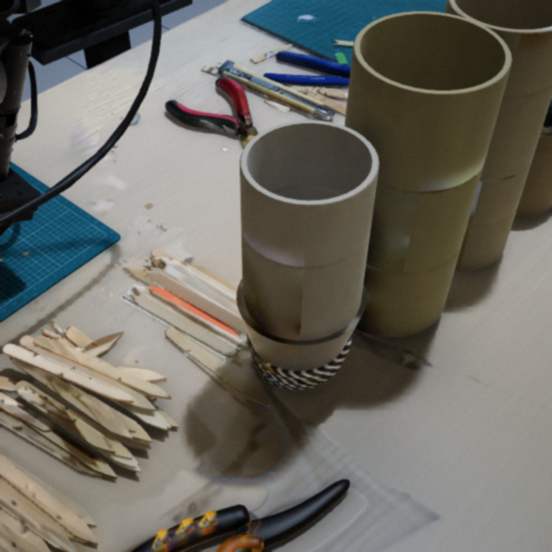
1. What's farther from the viewpoint: the stick located at (18, 411) or the red handled pliers located at (240, 103)? Reply in plain English.
The red handled pliers, it's more distant.
2. Distance of the surface at (428, 172) from the lens (centimeters)? Reply in plain English.
The camera is 49.1 cm from the surface at (428, 172).
3. which of the tube located at (282, 211) and the surface at (132, 395) does the camera see from farther away
Reply in plain English.
The surface at (132, 395).
4. camera to the blue nippers located at (331, 80) distance pls
Measure in centimeters. Reply in plain English.
84.1 cm, roughly.
5. What's the spatial distance between the surface at (135, 285) and the tube located at (282, 211) (centimeters)? Reply in plain English.
Just about 23.7 cm.
